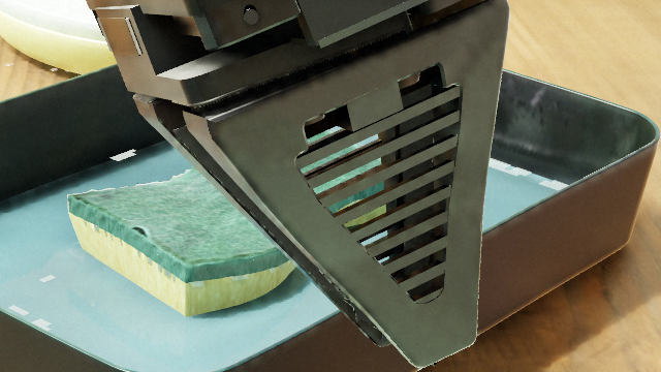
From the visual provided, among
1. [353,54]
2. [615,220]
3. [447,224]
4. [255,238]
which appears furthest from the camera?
[615,220]

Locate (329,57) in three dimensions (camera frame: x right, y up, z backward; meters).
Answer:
(0.000, 0.025, -0.343)

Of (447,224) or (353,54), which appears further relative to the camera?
(447,224)

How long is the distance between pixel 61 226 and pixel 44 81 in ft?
0.56

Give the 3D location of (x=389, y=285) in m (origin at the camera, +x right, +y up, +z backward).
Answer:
(0.012, -0.021, -0.370)

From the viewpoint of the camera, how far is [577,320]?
1.946 feet

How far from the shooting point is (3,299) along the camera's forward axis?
0.56 metres

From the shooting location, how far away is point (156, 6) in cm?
34.3

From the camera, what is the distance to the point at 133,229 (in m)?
0.57

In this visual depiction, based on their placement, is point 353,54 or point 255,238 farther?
point 255,238

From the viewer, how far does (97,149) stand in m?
0.66

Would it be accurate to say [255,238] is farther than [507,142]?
No

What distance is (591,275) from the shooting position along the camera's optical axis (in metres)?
0.62

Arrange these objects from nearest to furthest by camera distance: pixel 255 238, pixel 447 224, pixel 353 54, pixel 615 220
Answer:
1. pixel 353 54
2. pixel 447 224
3. pixel 255 238
4. pixel 615 220

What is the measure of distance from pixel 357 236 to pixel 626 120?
30.9 cm

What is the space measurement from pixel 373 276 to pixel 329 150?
0.107 feet

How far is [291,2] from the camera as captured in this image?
1.056ft

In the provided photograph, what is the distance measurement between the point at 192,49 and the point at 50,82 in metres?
0.42

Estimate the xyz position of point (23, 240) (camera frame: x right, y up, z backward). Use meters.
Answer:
(-0.105, -0.019, -0.604)

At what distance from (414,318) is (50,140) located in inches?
11.72

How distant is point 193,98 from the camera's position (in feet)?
1.11

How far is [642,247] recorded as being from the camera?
25.54 inches

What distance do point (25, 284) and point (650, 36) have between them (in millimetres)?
407
